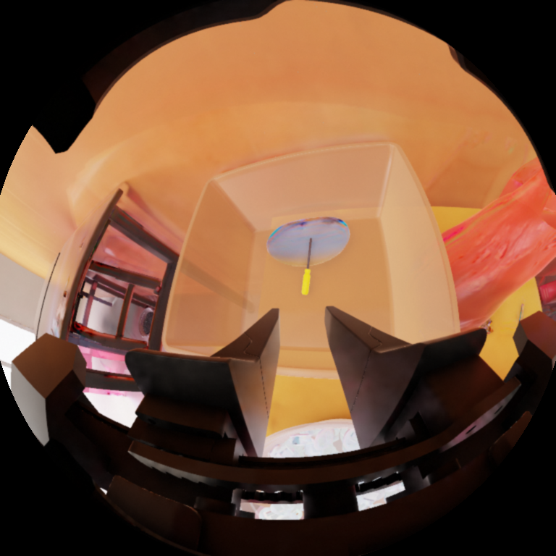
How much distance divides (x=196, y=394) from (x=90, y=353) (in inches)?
60.19

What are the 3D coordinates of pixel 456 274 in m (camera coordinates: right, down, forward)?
(0.203, -0.005, 0.163)

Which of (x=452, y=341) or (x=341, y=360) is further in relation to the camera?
(x=341, y=360)

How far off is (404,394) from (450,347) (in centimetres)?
1.6

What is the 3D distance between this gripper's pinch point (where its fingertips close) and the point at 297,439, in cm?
19.1

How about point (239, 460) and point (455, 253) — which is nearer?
point (239, 460)

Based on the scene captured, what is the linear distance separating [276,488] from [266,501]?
0.024 metres

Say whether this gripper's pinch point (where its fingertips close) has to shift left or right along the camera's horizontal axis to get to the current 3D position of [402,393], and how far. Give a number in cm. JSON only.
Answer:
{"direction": "right", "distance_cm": 1.8}

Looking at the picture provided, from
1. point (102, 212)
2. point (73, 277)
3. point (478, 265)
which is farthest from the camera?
point (102, 212)

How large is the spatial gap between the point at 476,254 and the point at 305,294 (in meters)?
0.251

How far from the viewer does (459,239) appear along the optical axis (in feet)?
0.480

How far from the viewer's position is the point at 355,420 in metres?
0.062

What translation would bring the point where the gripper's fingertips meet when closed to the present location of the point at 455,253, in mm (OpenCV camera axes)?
(179, -48, 47)

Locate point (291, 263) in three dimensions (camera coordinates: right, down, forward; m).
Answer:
(0.023, -0.024, 0.343)

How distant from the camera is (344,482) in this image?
0.020m

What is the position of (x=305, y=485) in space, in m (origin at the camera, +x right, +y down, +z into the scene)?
(0.004, 0.034, 0.020)

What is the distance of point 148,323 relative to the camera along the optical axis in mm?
1096

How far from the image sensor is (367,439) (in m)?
0.050

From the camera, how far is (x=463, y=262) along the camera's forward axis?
151 mm

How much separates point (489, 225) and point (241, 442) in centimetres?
24.3

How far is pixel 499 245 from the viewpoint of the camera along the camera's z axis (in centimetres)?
10.8

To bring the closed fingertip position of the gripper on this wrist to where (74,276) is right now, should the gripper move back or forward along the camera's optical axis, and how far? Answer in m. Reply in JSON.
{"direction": "forward", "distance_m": 0.114}

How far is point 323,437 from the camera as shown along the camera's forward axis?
17.9 cm

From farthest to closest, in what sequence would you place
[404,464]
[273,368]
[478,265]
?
1. [478,265]
2. [273,368]
3. [404,464]

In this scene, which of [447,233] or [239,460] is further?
[447,233]

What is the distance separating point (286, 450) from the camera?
7.06 inches

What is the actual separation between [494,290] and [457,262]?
0.233 ft
